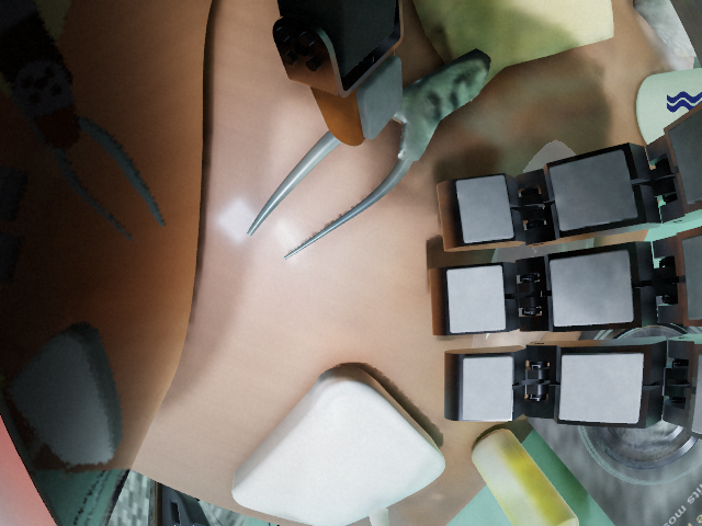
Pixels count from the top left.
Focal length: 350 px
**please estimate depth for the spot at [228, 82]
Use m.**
0.146 metres

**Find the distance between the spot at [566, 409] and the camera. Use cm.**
10.8 centimetres

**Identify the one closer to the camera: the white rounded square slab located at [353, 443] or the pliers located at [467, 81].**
the pliers

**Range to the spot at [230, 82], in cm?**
14.6 centimetres

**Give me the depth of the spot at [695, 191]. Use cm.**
7.1 centimetres

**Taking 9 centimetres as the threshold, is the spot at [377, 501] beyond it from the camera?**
yes

